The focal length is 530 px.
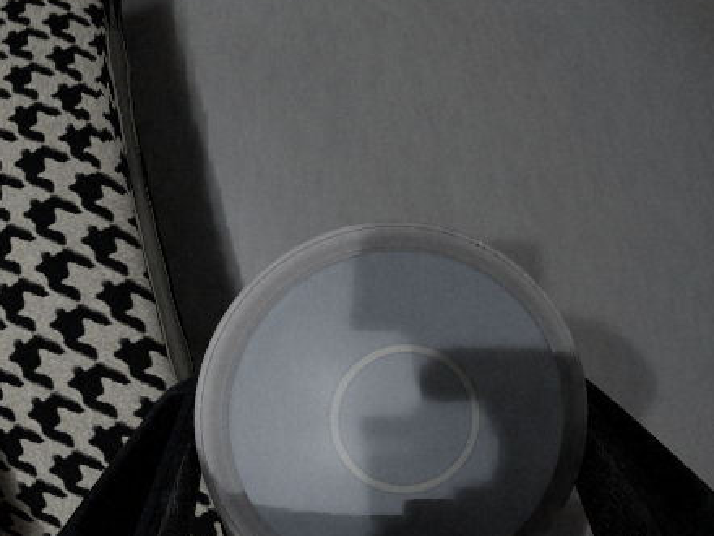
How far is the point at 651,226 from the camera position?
1.039 ft

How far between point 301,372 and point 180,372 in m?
0.130

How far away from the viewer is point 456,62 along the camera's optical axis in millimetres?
344

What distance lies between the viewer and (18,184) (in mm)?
192

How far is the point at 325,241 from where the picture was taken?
102mm

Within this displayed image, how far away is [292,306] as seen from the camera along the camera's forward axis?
0.093 metres

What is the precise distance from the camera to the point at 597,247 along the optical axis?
31.0cm

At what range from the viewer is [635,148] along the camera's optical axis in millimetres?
335

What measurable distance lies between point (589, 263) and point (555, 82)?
0.137 meters

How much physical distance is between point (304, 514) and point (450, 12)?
1.203 ft

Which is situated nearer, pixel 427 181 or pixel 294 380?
pixel 294 380

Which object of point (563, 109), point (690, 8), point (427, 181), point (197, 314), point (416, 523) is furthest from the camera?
point (690, 8)

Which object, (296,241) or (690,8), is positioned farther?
(690,8)

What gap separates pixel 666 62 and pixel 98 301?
1.434 feet

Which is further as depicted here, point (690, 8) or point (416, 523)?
point (690, 8)

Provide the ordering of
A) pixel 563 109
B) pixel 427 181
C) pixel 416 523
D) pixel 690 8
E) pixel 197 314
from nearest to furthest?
pixel 416 523, pixel 197 314, pixel 427 181, pixel 563 109, pixel 690 8

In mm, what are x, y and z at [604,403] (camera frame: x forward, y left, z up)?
(103, -54, -29)

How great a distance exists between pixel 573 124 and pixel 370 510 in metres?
0.326

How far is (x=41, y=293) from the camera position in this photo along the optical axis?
0.187 meters

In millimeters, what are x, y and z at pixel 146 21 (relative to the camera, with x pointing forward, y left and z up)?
(342, 157, 185)

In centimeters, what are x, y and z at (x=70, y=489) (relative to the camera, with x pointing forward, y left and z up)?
(17.9, 11.6, -9.1)

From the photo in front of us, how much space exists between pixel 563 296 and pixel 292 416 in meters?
0.253

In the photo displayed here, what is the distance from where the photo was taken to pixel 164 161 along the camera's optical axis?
1.022 feet
